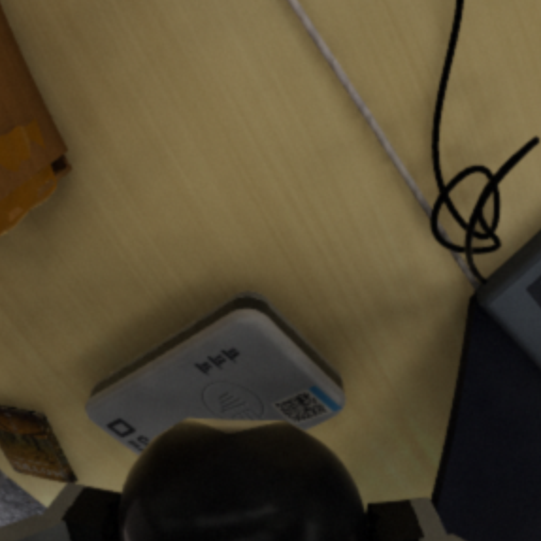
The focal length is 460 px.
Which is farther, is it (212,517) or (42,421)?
(42,421)

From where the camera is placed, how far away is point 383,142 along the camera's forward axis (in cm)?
18.2

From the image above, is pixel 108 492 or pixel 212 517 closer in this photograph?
pixel 212 517

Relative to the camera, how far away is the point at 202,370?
0.726 feet

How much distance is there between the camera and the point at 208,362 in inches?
8.60

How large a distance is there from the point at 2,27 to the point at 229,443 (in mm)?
185

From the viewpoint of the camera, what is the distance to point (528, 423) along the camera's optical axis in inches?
8.10

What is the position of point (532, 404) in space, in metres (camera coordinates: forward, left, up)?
(0.213, -0.138, -0.077)

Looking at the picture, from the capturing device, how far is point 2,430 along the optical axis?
292mm

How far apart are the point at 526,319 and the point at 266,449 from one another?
18.8 centimetres

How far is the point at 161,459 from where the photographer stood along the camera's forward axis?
3.30 inches

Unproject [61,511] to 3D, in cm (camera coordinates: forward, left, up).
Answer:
(8.9, 4.7, -5.7)

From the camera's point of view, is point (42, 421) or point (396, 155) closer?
point (396, 155)

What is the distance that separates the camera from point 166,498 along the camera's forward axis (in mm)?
77

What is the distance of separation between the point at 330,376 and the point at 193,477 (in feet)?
0.534

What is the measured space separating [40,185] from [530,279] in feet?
0.746

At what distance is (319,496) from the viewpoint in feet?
0.262
